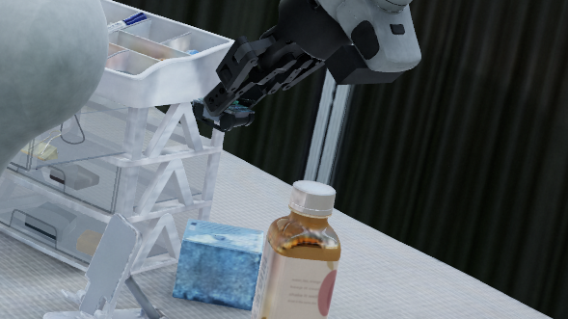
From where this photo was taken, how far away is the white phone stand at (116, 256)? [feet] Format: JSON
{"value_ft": 4.2}
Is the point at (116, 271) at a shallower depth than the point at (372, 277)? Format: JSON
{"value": true}
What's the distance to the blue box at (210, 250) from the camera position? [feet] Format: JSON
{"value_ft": 4.6}
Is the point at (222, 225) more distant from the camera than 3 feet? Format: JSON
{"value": true}
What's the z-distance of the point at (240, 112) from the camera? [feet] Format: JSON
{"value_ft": 4.5}
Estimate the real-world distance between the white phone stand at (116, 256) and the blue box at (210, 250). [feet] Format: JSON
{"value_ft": 0.5}
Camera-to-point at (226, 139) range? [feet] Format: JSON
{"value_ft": 7.5}
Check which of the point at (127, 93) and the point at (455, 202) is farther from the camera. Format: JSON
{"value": "point at (455, 202)"}
